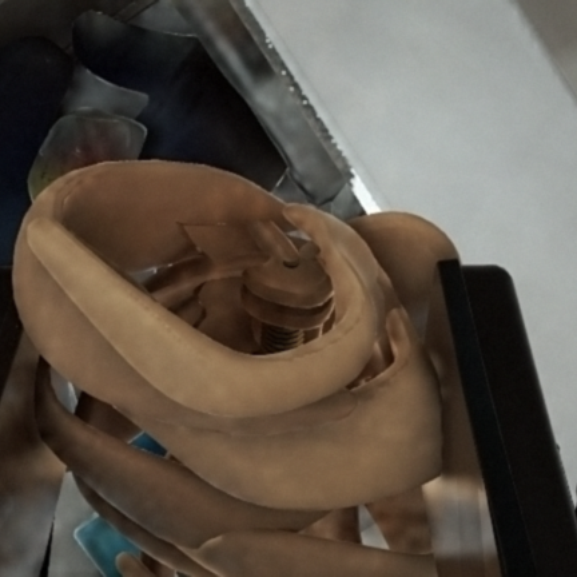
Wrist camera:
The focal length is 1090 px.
> Should the end effector go left or right so it's aligned with the surface at (x=516, y=34)?
Right, that's it.
> How much more must the gripper move forward for its fingers to be level with the surface at (x=516, y=34)? Give it in mm.
Around 148 mm forward.
